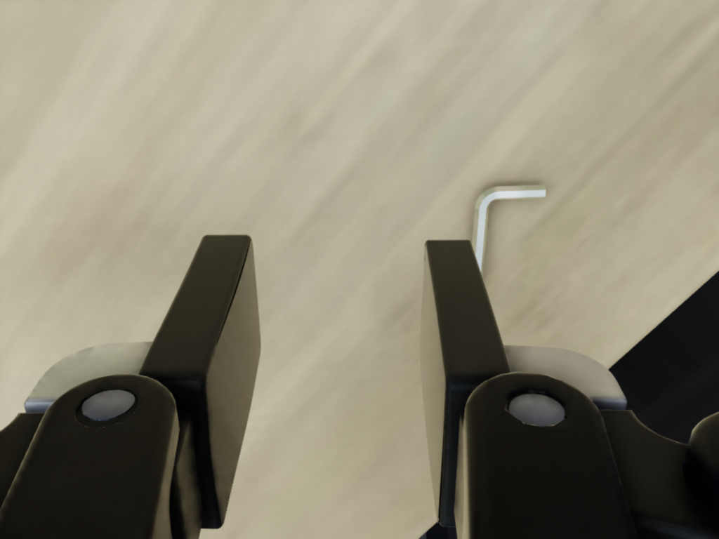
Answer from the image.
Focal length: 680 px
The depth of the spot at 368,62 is 6.1 inches.
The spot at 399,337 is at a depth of 7.2 inches.
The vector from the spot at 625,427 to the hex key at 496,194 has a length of 4.0 inches.
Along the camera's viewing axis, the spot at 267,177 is 6.5 inches out.
